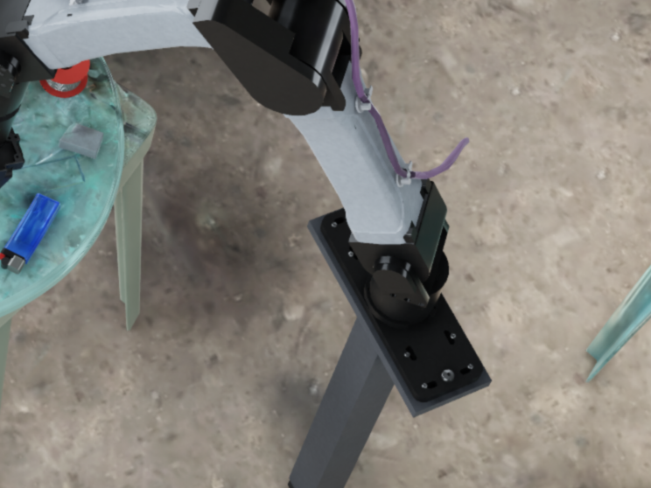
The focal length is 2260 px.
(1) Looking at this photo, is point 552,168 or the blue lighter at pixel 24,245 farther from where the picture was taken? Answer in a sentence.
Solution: Point 552,168 is further away.
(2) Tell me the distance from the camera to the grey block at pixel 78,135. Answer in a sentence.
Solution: I'd estimate 2.09 m.
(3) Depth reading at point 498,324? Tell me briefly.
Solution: About 2.62 m from the camera.
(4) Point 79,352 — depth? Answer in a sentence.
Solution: It's 2.51 m away.
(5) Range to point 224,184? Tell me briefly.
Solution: About 2.64 m from the camera.
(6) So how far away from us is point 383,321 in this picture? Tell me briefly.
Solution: Estimated at 2.04 m.
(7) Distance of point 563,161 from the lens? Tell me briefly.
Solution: 2.74 m.
